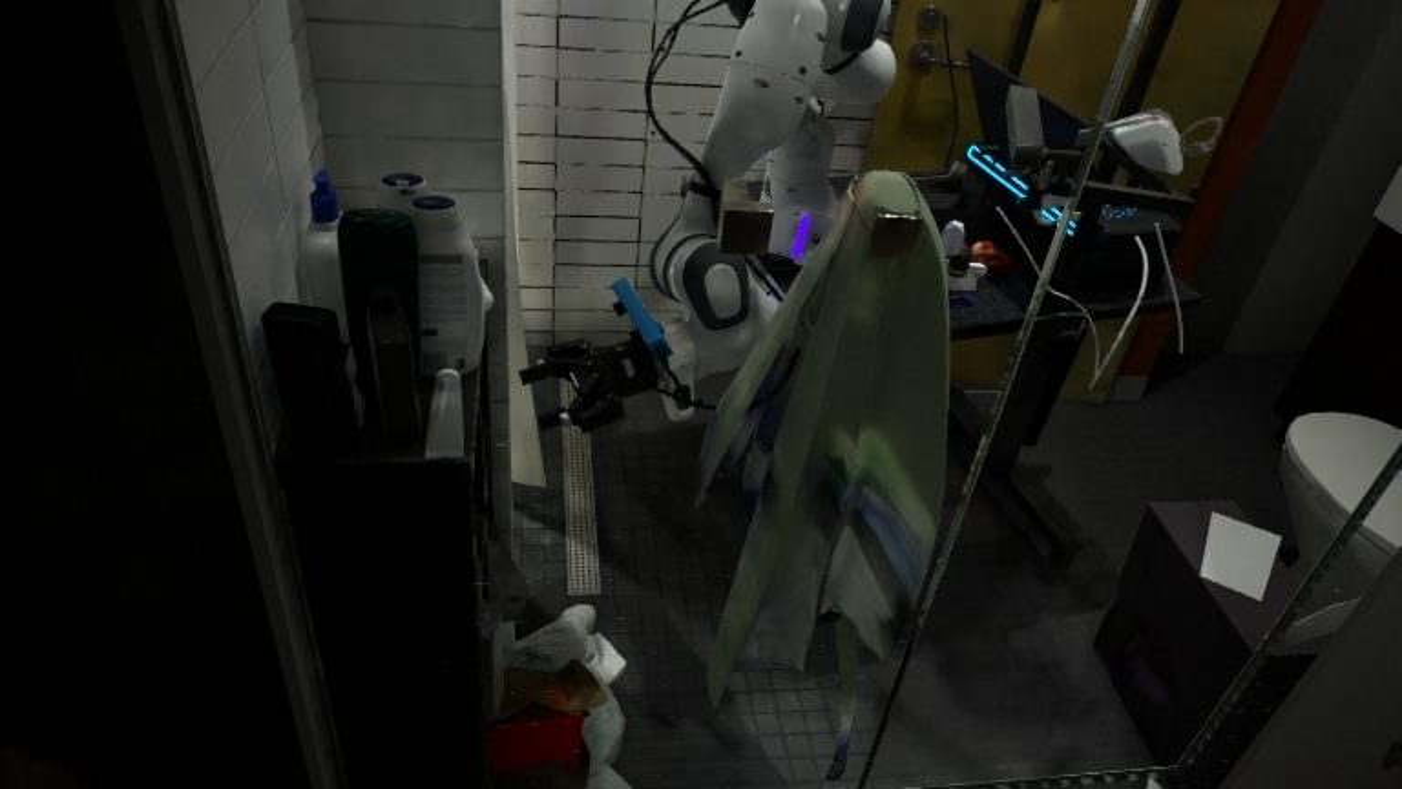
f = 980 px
the black bottle at x=313, y=408 - width: 2.8 inches
the white paper at x=1251, y=559/the small white tube at x=446, y=411 closer to camera: The small white tube
far object the dark brown bottle at x=391, y=338 vs the green towel at x=837, y=452: The green towel
depth reading for the black bottle at x=313, y=408: 40.5 inches
